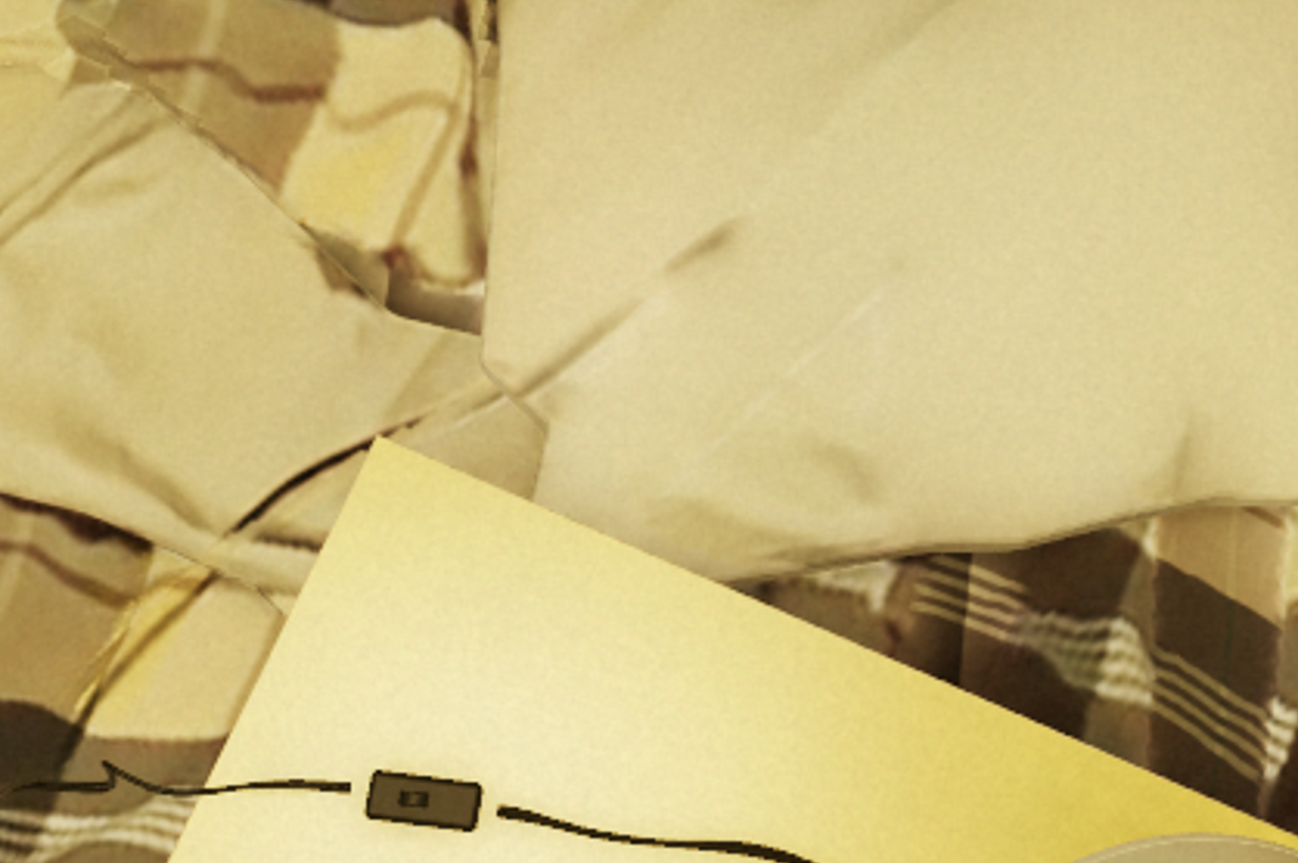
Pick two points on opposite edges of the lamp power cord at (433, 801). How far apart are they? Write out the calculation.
Physical size ≈ 4.9 cm
Endpoints: (366, 793), (480, 808)
Size in the image = √((480 - 366)² + (808 - 793)²) = 115 px
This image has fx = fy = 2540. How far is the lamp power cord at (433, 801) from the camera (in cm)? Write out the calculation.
Distance from the camera = focal length · physical size / size in the image = 2540 · 4.9 / 115 = 108.2 cm
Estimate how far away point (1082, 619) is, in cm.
158.8
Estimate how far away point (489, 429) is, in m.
1.55
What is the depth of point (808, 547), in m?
1.54
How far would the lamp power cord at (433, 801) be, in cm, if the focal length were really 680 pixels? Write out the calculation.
Distance from the camera = focal length · physical size / size in the image = 680 · 4.9 / 115 = 29.0 cm
